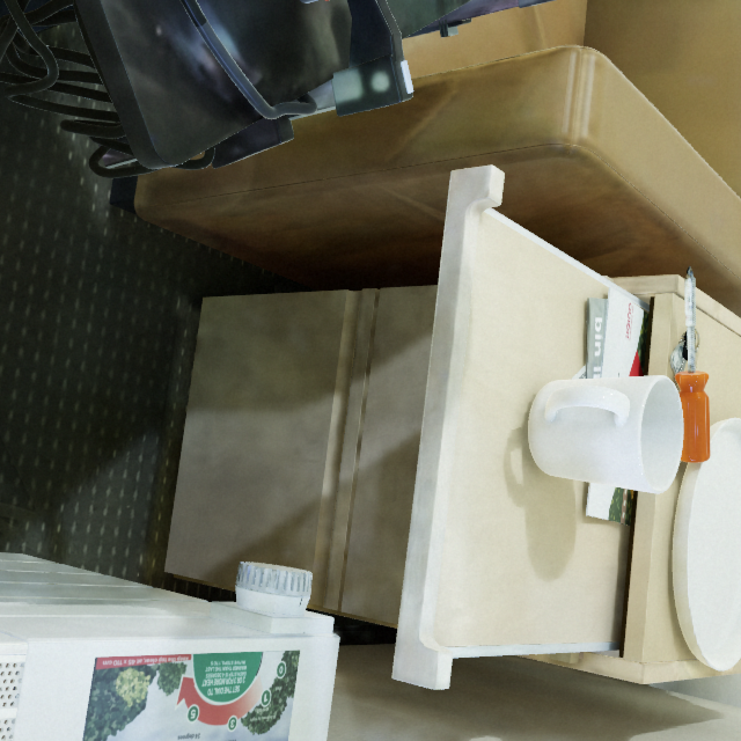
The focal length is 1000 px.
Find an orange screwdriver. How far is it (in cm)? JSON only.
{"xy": [698, 412], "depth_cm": 96.2}
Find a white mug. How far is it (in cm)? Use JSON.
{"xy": [646, 456], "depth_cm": 82.9}
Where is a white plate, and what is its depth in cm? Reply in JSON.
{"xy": [721, 617], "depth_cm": 107.7}
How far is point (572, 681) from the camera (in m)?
1.56
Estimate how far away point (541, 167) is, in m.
0.96
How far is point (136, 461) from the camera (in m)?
1.42
